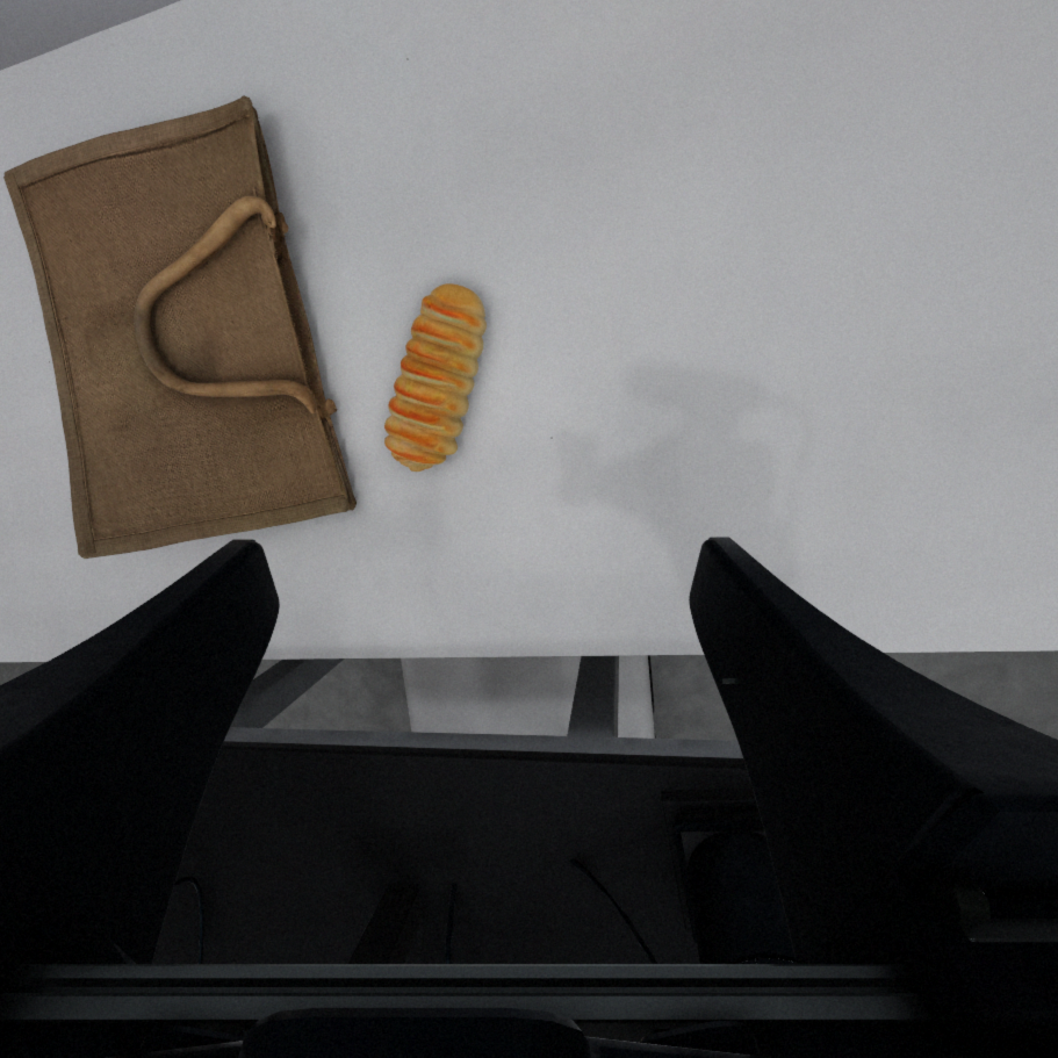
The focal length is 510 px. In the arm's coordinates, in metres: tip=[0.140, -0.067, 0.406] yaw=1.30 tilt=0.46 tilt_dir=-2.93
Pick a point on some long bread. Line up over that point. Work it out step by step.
Long bread: pixel (419, 446)
Where the gripper would land: (584, 464)
Error right in the image ≈ -0.140 m
Error up in the image ≈ 0.015 m
Image right, in the arm's axes = (cos(yaw), sin(yaw)) = (cos(1.30), sin(1.30)) = (0.267, 0.964)
Image up, in the arm's axes = (-sin(yaw), cos(yaw)) = (-0.964, 0.267)
Move = error right × image right + error up × image up = -0.140 × (0.267, 0.964) + 0.015 × (-0.964, 0.267) = (-0.052, -0.131) m
Goal = tip + move = (0.140, -0.067) + (-0.052, -0.131) = (0.088, -0.198) m
Distance to move = √((-0.052)² + (-0.131)²) = 0.141 m
Already lined up (within 0.02 m)? 0.141 ≥ 0.02, so no
